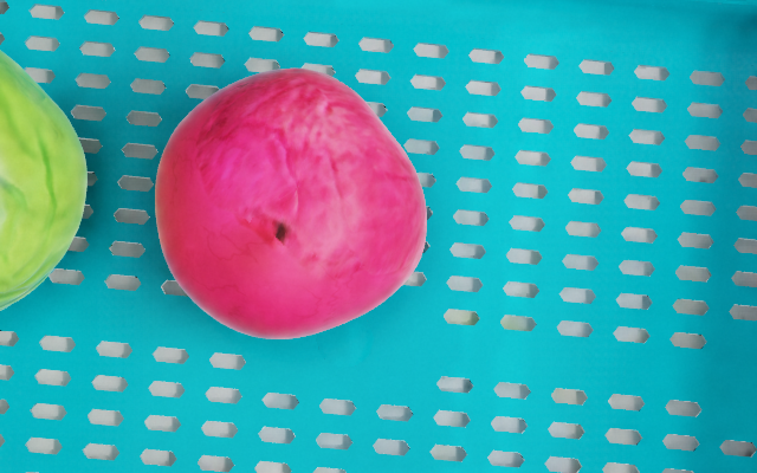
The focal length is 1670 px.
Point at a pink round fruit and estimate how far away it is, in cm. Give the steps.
Position in the image: (278, 180)
Edge pixels: (226, 86), (344, 322)
Apparent size = √((344 − 226)² + (322 − 86)²) = 264 px
True size ≈ 6.3 cm
Distance = focal length × true size ÷ apparent size = 1670 × 6.3 ÷ 264 = 39.9 cm
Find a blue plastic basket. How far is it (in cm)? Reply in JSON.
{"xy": [683, 43], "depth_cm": 45.5}
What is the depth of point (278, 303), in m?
0.389
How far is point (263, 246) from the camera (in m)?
0.384
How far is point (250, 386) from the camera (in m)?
0.439
